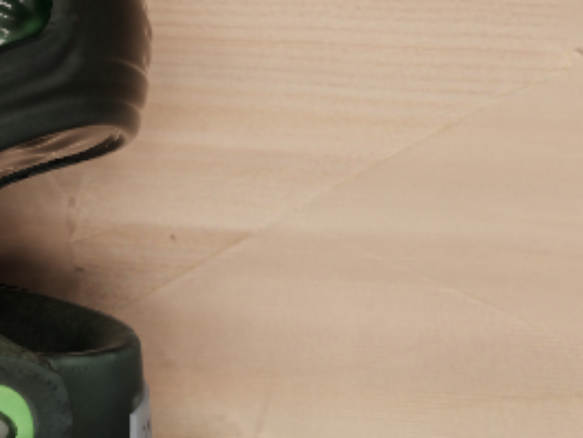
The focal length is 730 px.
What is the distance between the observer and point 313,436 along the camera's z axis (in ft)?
0.495

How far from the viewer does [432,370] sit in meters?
0.158

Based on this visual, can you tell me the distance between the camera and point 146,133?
14.8cm

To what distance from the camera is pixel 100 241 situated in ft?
0.472

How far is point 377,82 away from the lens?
6.33 inches

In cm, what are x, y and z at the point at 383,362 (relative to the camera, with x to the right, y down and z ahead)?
(1.6, 2.7, 15.5)

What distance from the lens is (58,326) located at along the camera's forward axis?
125 millimetres

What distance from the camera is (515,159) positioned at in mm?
166

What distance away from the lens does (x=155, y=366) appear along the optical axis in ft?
0.474

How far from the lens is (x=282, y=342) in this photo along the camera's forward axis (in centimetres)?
15.1
